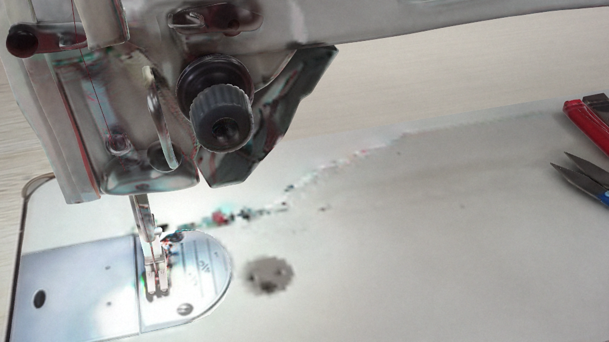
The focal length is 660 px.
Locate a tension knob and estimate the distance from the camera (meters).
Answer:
(225, 117), 0.188 meters

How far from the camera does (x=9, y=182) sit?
369mm

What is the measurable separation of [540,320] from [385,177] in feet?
0.378

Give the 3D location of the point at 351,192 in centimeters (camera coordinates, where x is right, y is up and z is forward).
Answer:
(2.5, -1.2, 35.4)

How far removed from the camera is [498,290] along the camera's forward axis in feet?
0.978

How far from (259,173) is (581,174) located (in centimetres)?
17.5

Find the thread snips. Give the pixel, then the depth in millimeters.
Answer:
(599, 190), 344 millimeters

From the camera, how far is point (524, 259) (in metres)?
0.312

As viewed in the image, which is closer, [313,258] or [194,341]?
[194,341]

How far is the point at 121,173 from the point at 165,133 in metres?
0.047

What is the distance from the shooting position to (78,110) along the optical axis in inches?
8.56

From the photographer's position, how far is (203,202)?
0.351 m

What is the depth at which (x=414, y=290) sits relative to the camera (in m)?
0.299

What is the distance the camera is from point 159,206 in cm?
34.9

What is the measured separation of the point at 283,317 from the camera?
289mm

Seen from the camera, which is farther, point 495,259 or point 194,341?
point 495,259

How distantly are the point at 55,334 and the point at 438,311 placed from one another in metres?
0.167

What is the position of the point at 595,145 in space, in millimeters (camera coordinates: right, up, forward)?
(168, 15, 382)
